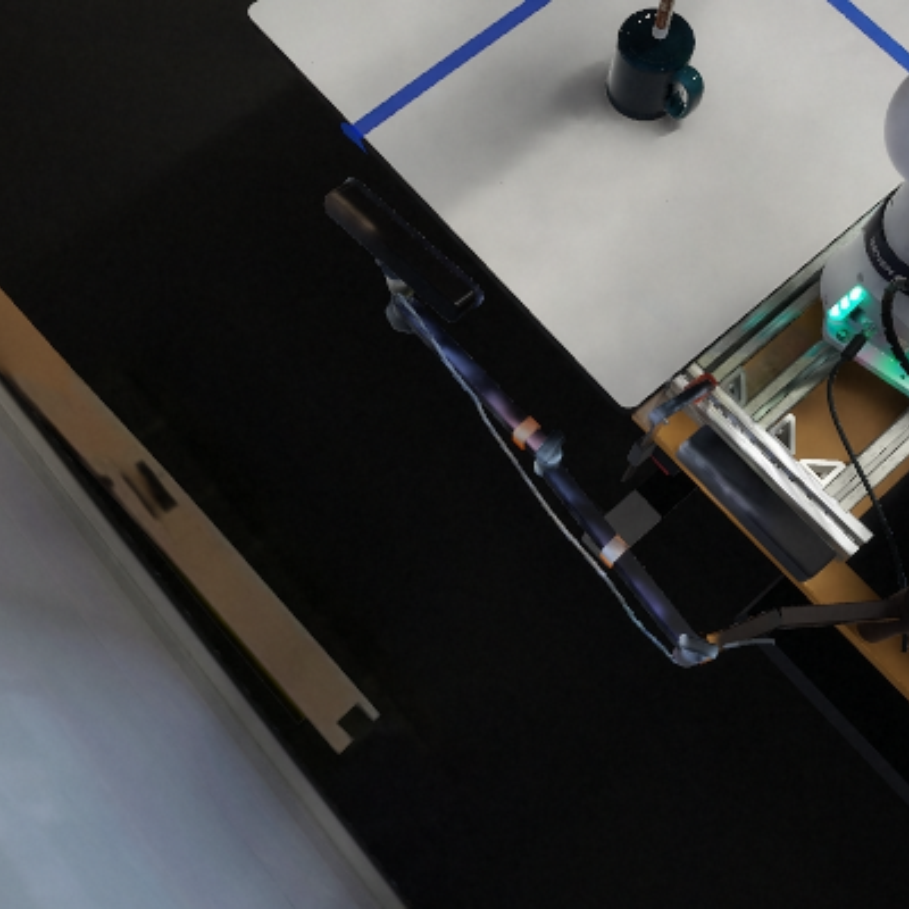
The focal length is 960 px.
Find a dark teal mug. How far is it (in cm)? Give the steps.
Location: (641, 67)
Edges: (611, 63), (690, 63)
Apparent span = 690 − 611 = 79 px
True span ≈ 9.6 cm
Distance = focal length × true span ÷ apparent span = 960 × 9.6 ÷ 79 = 116.7 cm
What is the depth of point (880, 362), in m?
1.085
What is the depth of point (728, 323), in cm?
116.9
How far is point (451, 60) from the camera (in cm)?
128.1
